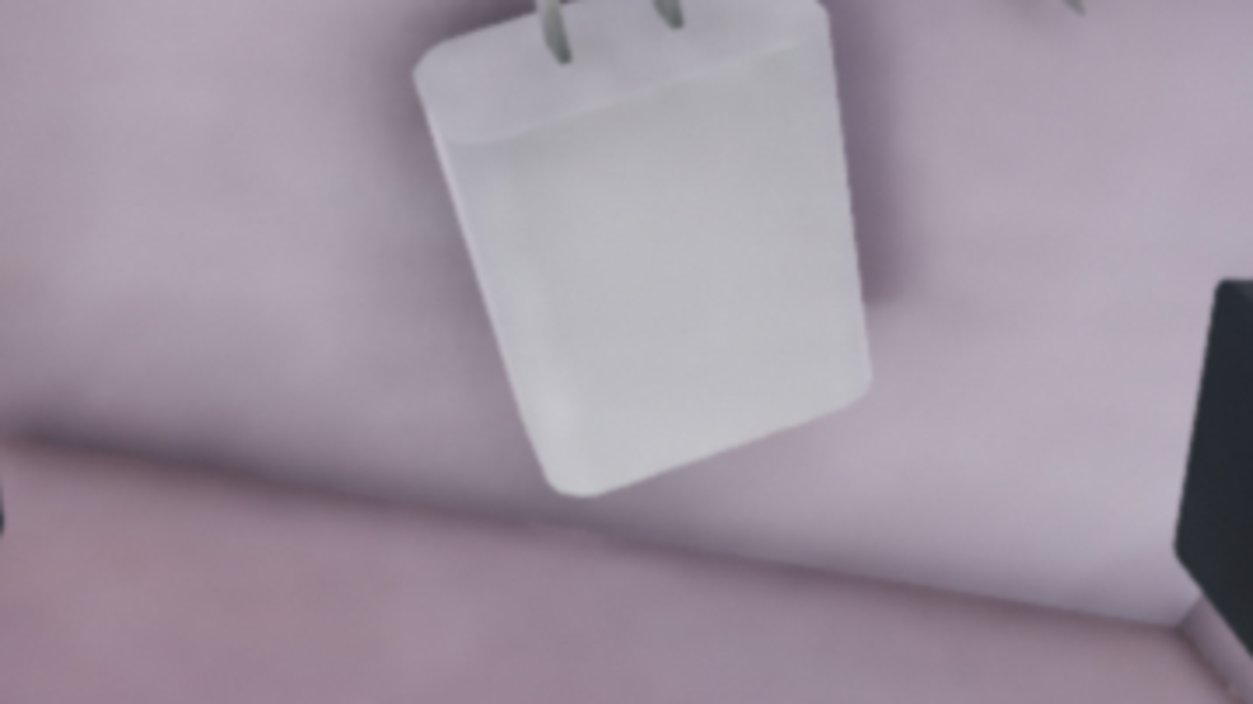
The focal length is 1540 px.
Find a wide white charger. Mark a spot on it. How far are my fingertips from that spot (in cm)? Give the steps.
Where the fingertips would meet: pixel (603, 344), depth ≈ 11.1 cm
Wide white charger: pixel (666, 306), depth ≈ 17.3 cm
Ahead = object depth − fingertip depth = 17.3 − 11.1 = 6.2 cm
Right of the fingertips ≈ 0.4 cm
Down from the fingertips ≈ -0.8 cm
Straight-line distance = √(ahead² + right² + down²) = √(6.2² + 0.4² + (-0.8)²) = 6.3 cm
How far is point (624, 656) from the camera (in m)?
0.206
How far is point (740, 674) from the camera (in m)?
0.214
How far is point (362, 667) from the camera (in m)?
0.182
